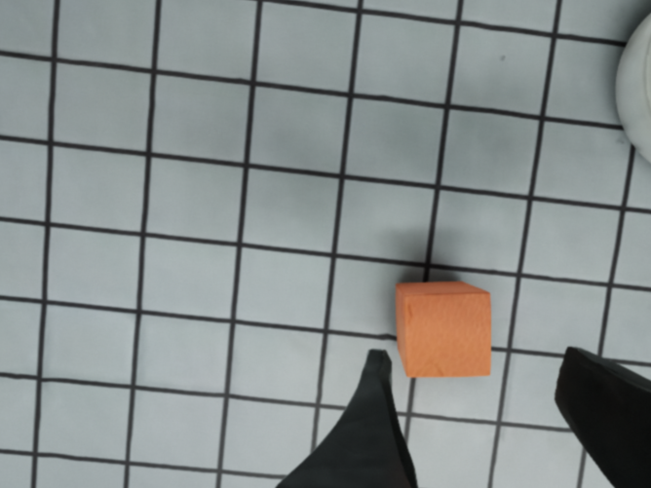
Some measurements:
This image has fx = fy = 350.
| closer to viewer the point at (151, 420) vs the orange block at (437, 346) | The orange block at (437, 346) |
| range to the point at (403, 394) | 17.4 cm |
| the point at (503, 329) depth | 16.8 cm |
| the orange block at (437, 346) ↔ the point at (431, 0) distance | 15.9 cm |
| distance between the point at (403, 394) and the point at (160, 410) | 12.5 cm |
